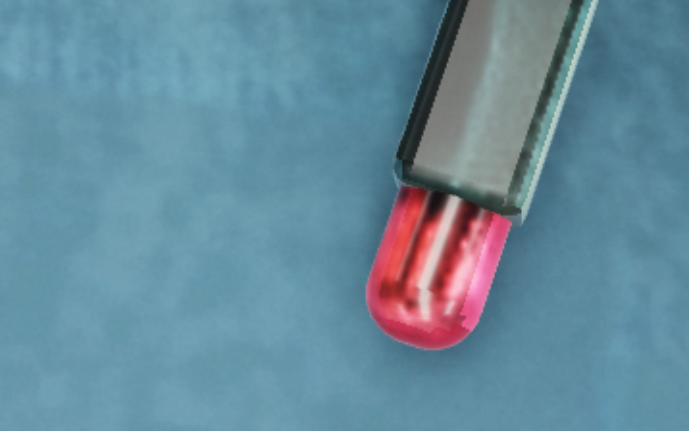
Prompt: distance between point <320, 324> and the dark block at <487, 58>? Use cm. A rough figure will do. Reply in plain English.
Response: Point <320, 324> and the dark block at <487, 58> are 9 cm apart.

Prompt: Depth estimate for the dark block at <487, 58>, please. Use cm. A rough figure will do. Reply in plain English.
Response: The dark block at <487, 58> appears at a camera distance of 57 cm.

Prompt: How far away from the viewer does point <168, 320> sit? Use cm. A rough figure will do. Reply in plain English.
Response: In this image, the depth of point <168, 320> is roughly 60 cm.

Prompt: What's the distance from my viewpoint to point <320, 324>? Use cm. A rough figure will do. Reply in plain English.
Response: The photo places point <320, 324> at a depth of 60 cm.

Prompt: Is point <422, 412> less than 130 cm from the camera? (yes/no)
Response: yes

